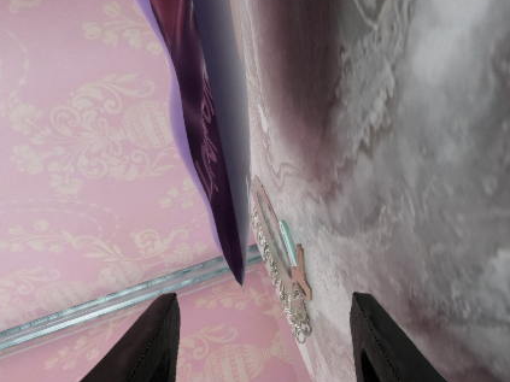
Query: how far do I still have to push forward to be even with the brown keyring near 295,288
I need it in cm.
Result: 13.2cm
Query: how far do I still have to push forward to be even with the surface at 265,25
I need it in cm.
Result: 10.1cm
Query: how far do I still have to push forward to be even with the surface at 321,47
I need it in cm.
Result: 4.3cm
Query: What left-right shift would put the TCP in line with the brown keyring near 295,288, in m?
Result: right by 0.024m
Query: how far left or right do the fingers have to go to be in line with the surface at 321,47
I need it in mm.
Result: right by 15mm
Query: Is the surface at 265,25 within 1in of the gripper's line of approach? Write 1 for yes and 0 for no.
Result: 0
